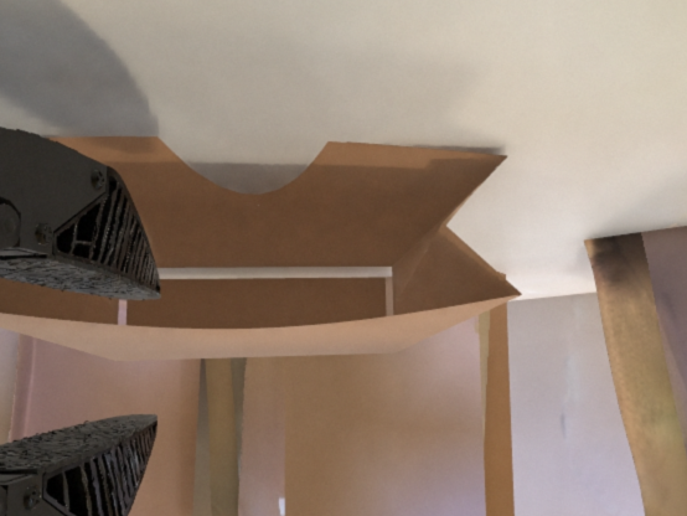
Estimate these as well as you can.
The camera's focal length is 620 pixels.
### So how far away from us is the standing brown paper bag seen at column 376, row 225 in this picture? Reply in plain English.
Depth: 362 millimeters.

### So how far away from us is pixel column 387, row 241 in this picture? Reply in plain English.
Depth: 404 millimeters.

### So how far away from us is pixel column 11, row 397 in this picture? Reply in plain English.
Depth: 573 millimeters.

### So how far away from us is pixel column 106, row 481 in this picture? Reply in plain English.
Depth: 146 millimeters.

### So how far away from us is pixel column 404, row 505 in this picture? Reply in plain English.
Depth: 516 millimeters.

### So how far away from us is pixel column 3, row 297 in this picture? Reply in plain English.
Depth: 256 millimeters.

### In this image, which is closer: pixel column 447, row 184 or pixel column 496, row 359? Reply in plain English.
It's pixel column 447, row 184.

### From pixel column 496, row 359, how far is the standing brown paper bag seen at column 376, row 225? Reply in plain English.
roughly 233 millimeters

